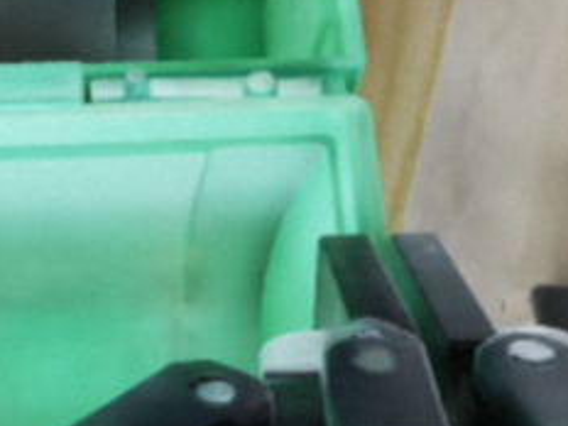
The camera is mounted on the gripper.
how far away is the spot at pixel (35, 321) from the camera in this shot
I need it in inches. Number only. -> 8.0
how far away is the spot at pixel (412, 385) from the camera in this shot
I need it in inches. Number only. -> 4.7
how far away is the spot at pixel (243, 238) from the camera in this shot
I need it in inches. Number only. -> 8.1
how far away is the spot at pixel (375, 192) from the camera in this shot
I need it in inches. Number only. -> 7.0
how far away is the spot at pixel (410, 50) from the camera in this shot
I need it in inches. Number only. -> 10.7
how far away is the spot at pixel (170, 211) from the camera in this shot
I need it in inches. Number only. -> 7.9
